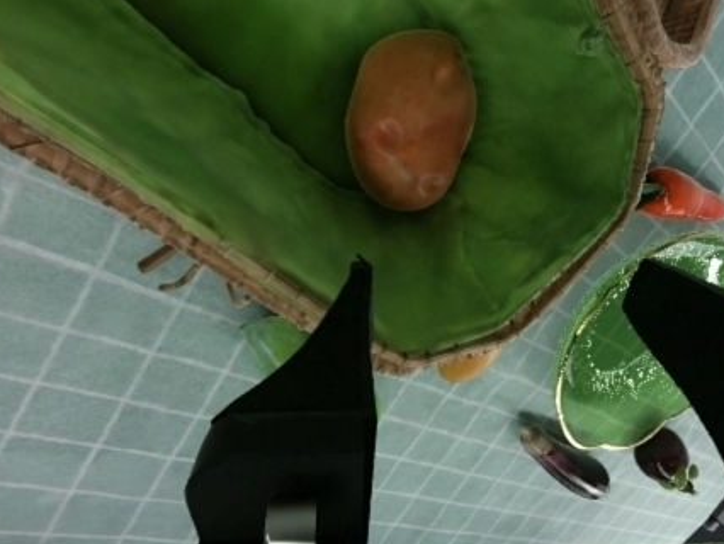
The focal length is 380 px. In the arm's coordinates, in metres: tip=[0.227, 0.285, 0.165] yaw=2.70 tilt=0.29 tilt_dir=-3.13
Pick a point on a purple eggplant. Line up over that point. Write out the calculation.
Purple eggplant: pixel (570, 475)
Spot straight below the gripper: (407, 204)
Gap right in the image ~ 0.204 m
Gap up in the image ~ -0.313 m
Image right, in the arm's axes = (cos(yaw), sin(yaw)) = (cos(2.70), sin(2.70)) = (-0.904, 0.427)
Image up, in the arm's axes = (-sin(yaw), cos(yaw)) = (-0.427, -0.904)
Move = gap right * image right + gap up * image up = 0.204 * (-0.904, 0.427) + (-0.313) * (-0.427, -0.904) = (-0.051, 0.370) m
New position = tip + move = (0.227, 0.285) + (-0.051, 0.370) = (0.176, 0.655) m
Distance to move = sqrt((-0.051)**2 + 0.370**2) = 0.373 m
Lined up to begin with (within 0.02 m)? 0.373 >= 0.02, so no
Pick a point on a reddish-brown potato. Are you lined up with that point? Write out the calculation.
Reddish-brown potato: pixel (415, 123)
Spot straight below the gripper: (407, 204)
Gap right in the image ~ -0.002 m
Gap up in the image ~ 0.042 m
Image right, in the arm's axes = (cos(yaw), sin(yaw)) = (cos(2.70), sin(2.70)) = (-0.904, 0.427)
Image up, in the arm's axes = (-sin(yaw), cos(yaw)) = (-0.427, -0.904)
Move = gap right * image right + gap up * image up = -0.002 * (-0.904, 0.427) + 0.042 * (-0.427, -0.904) = (-0.016, -0.039) m
New position = tip + move = (0.227, 0.285) + (-0.016, -0.039) = (0.211, 0.246) m
Distance to move = sqrt((-0.016)**2 + (-0.039)**2) = 0.042 m
Lined up (within 0.02 m)? 0.042 >= 0.02, so no
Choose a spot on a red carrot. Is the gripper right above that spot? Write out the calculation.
Red carrot: pixel (675, 191)
Spot straight below the gripper: (407, 204)
Gap right in the image ~ 0.232 m
Gap up in the image ~ -0.012 m (as if seen from straight overhead; perspective puts the point's pixel above the landing spot)
Image right, in the arm's axes = (cos(yaw), sin(yaw)) = (cos(2.70), sin(2.70)) = (-0.904, 0.427)
Image up, in the arm's axes = (-sin(yaw), cos(yaw)) = (-0.427, -0.904)
Move = gap right * image right + gap up * image up = 0.232 * (-0.904, 0.427) + (-0.012) * (-0.427, -0.904) = (-0.205, 0.110) m
New position = tip + move = (0.227, 0.285) + (-0.205, 0.110) = (0.022, 0.395) m
Distance to move = sqrt((-0.205)**2 + 0.110**2) = 0.233 m
Lined up (within 0.02 m)? 0.233 >= 0.02, so no
